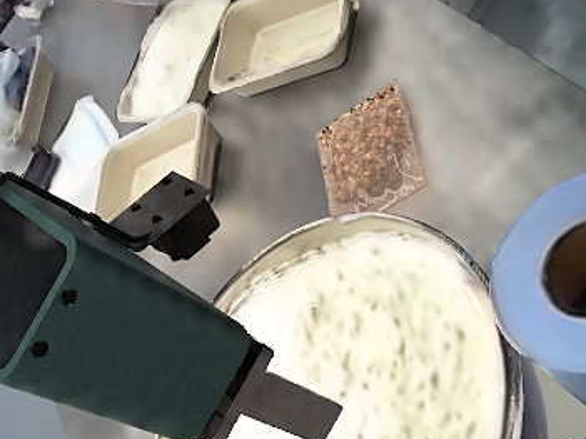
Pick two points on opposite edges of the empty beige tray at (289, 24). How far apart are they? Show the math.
Actual span ~ 17.7 cm
Opposite edges: (215, 56), (358, 7)
Span in the image = sqrt((358 - 215)**2 + (56 - 7)**2) = 151 px
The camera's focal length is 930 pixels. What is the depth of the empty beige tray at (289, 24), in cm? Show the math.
Depth = focal length * actual span / span in the image = 930 * 17.7 / 151 = 109.0 cm
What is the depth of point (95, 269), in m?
0.25
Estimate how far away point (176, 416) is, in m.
0.29
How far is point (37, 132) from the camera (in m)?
1.42
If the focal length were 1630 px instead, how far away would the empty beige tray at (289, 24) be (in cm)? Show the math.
Depth = focal length * actual span / span in the image = 1630 * 17.7 / 151 = 191.1 cm
